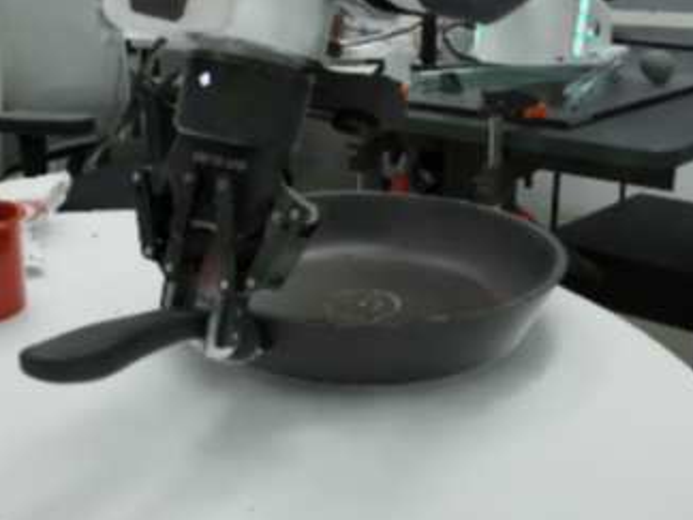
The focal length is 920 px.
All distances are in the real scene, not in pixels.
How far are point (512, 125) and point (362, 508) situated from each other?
0.674 metres

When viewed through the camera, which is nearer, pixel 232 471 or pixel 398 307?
pixel 232 471

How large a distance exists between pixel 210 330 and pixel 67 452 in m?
0.112

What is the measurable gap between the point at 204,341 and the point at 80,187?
5.979 feet

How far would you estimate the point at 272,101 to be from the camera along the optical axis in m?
0.512

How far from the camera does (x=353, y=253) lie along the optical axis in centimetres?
84.8

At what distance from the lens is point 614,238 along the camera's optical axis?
5.961ft

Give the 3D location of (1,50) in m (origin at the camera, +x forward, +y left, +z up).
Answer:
(2.063, 0.787, 0.477)

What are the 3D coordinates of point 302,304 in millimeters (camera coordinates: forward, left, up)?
(738, 35, -36)

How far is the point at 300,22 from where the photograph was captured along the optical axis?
50.5 centimetres

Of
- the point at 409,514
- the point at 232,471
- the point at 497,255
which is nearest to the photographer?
the point at 409,514

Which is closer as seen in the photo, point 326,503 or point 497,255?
point 326,503

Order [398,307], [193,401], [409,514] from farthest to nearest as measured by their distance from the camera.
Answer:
1. [398,307]
2. [193,401]
3. [409,514]

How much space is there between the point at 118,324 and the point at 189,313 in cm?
5.8

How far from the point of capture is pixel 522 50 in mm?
1152

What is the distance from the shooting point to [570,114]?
1076 millimetres

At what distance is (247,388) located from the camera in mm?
620

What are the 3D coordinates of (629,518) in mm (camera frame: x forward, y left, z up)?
(488, -146, -134)

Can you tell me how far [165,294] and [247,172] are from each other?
0.095m

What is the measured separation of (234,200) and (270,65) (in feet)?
0.258

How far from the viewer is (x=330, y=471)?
52.6 cm

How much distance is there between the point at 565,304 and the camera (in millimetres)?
766

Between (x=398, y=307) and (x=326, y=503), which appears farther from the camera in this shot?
(x=398, y=307)
